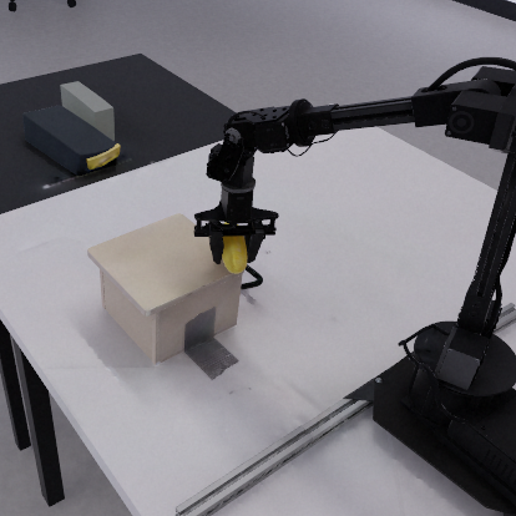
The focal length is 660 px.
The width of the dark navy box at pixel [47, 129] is 10.8 cm.
